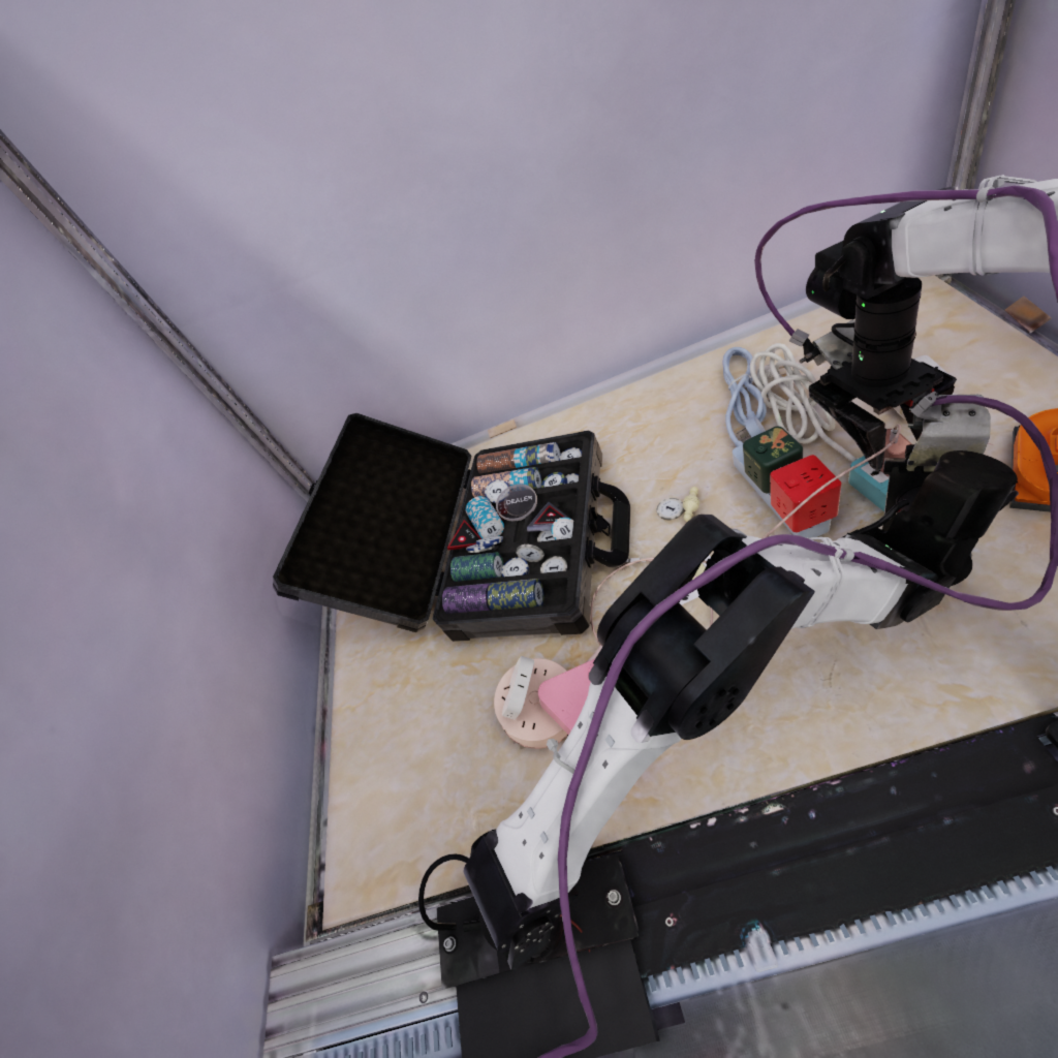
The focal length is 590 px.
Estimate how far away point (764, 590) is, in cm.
36.2
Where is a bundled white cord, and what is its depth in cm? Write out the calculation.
Position in the image: (767, 376)
Edge pixels: (765, 349), (817, 437)
Size in pixels = sqrt((817 - 765)**2 + (437 - 349)**2) = 102 px
Actual size ~ 15.9 cm
Distance from the camera = focal length * actual size / size in pixels = 590 * 15.9 / 102 = 92.0 cm
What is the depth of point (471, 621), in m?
0.780
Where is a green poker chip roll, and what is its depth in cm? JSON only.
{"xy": [474, 563], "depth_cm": 82.2}
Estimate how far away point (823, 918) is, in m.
0.516
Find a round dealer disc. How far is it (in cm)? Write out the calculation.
Position in the image: (520, 494)
Edge pixels: (498, 511), (534, 493)
Size in pixels = sqrt((534 - 498)**2 + (511 - 493)**2) = 40 px
Actual size ~ 6.2 cm
Distance from the camera = focal length * actual size / size in pixels = 590 * 6.2 / 40 = 91.5 cm
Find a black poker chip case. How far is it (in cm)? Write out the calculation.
Position in the image: (378, 526)
Edge pixels: (299, 519), (629, 543)
Size in pixels = sqrt((629 - 299)**2 + (543 - 519)**2) = 331 px
Actual size ~ 46.8 cm
Distance from the camera = focal length * actual size / size in pixels = 590 * 46.8 / 331 = 83.4 cm
